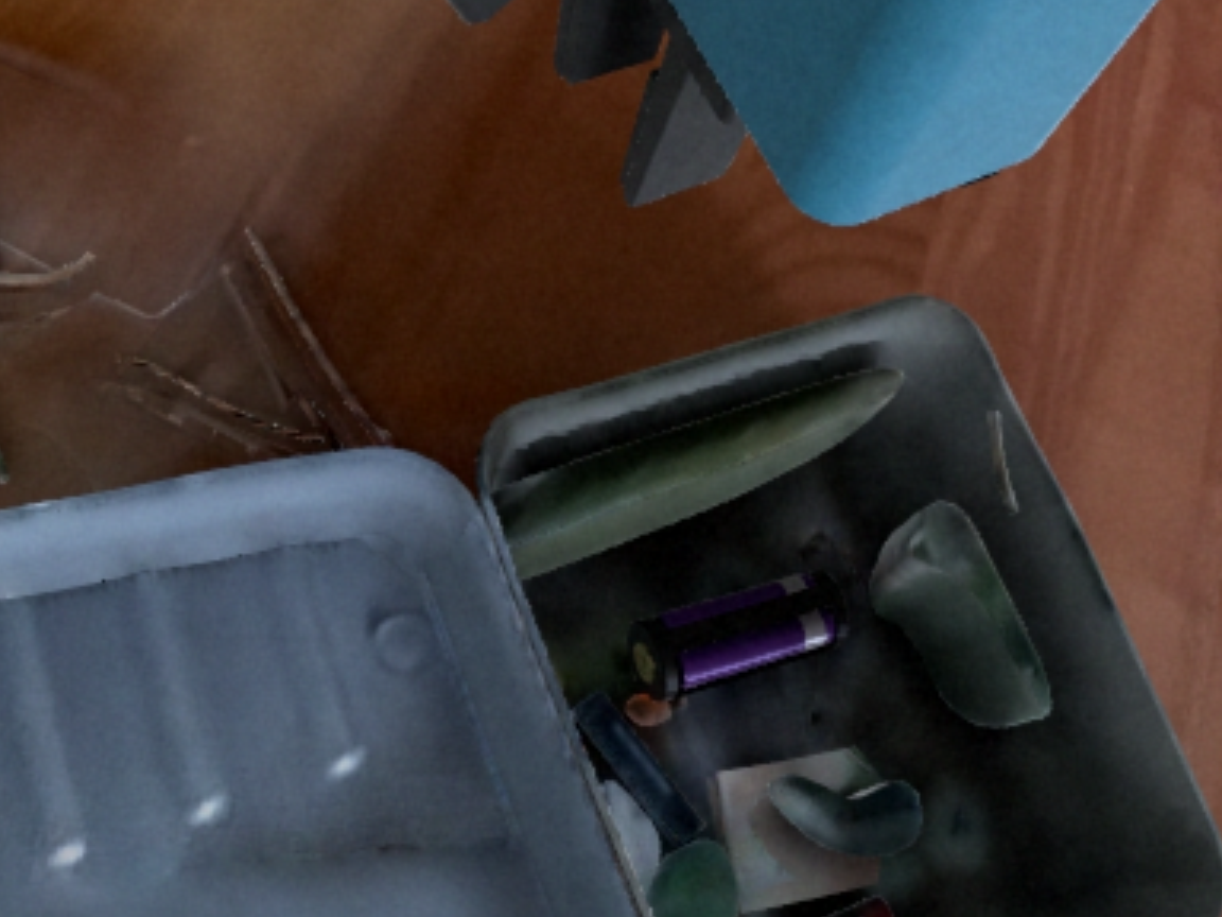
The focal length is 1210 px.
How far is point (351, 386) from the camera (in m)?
0.322
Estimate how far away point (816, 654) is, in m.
0.317
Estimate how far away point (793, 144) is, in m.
0.157
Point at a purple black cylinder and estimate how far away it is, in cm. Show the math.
Position in the image: (698, 641)
Edges: (633, 665), (845, 605)
Size in pixels = √((845 - 633)² + (665 - 605)²) = 220 px
Actual size ≈ 5.6 cm
Distance from the camera = focal length × actual size / size in pixels = 1210 × 5.6 / 220 = 30.8 cm
